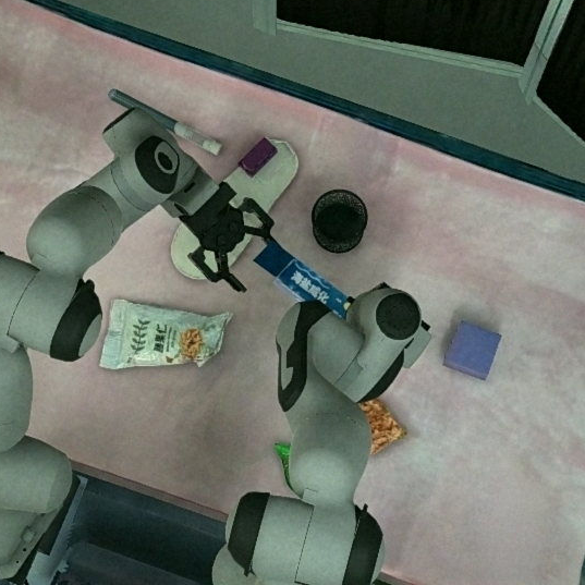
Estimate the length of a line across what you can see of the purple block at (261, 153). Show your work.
Actual size: about 6.4 cm
Endpoints: (244, 171), (271, 143)
Apparent size = sqrt((271 - 244)^2 + (171 - 143)^2) = 39 px
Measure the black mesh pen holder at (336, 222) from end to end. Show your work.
Actual size: about 9.0 cm
Endpoints: (311, 221), (367, 221)
Apparent size = 367 - 311 = 56 px
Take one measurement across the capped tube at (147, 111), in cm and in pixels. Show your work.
Actual size: about 19.2 cm
Endpoints: (109, 92), (211, 145)
Apparent size = sqrt((211 - 109)^2 + (145 - 92)^2) = 115 px
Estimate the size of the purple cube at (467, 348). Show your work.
Actual size: about 7.3 cm
Endpoints: (451, 342), (493, 358)
Apparent size = sqrt((493 - 451)^2 + (358 - 342)^2) = 45 px
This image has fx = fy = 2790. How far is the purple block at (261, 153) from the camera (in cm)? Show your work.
Distance from the camera = focal length * actual size / apparent size = 2790 * 6.4 / 39 = 457.8 cm
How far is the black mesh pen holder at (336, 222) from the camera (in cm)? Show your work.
Distance from the camera = focal length * actual size / apparent size = 2790 * 9.0 / 56 = 448.4 cm
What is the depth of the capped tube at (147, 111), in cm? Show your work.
Distance from the camera = focal length * actual size / apparent size = 2790 * 19.2 / 115 = 465.8 cm
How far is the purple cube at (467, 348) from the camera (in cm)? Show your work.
Distance from the camera = focal length * actual size / apparent size = 2790 * 7.3 / 45 = 452.6 cm
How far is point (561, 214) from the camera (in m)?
4.605
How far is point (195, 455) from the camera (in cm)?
452.0
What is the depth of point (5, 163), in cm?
460.2
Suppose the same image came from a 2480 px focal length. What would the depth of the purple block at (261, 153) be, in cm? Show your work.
Distance from the camera = focal length * actual size / apparent size = 2480 * 6.4 / 39 = 407.0 cm
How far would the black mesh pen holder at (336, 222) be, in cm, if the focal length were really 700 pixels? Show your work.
Distance from the camera = focal length * actual size / apparent size = 700 * 9.0 / 56 = 112.5 cm
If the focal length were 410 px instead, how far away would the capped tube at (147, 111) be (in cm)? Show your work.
Distance from the camera = focal length * actual size / apparent size = 410 * 19.2 / 115 = 68.5 cm
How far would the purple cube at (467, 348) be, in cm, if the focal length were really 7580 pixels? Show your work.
Distance from the camera = focal length * actual size / apparent size = 7580 * 7.3 / 45 = 1229.6 cm
